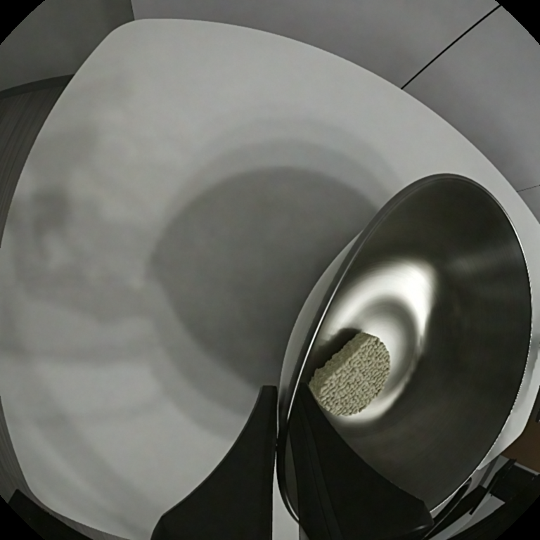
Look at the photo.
measured fingertip distance to the rice at [342, 394] (cm) ... 7.0
